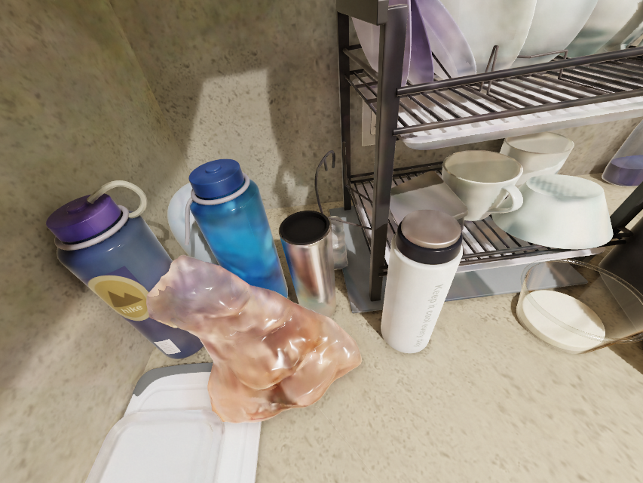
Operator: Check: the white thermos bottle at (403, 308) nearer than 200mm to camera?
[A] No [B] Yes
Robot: [A] No
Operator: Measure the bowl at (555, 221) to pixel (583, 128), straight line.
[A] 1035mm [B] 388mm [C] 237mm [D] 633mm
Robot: [B] 388mm
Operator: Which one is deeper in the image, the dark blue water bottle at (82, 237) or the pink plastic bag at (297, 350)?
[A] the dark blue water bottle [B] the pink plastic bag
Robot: [B] the pink plastic bag
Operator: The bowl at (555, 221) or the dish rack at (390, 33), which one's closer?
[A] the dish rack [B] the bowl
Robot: [A] the dish rack
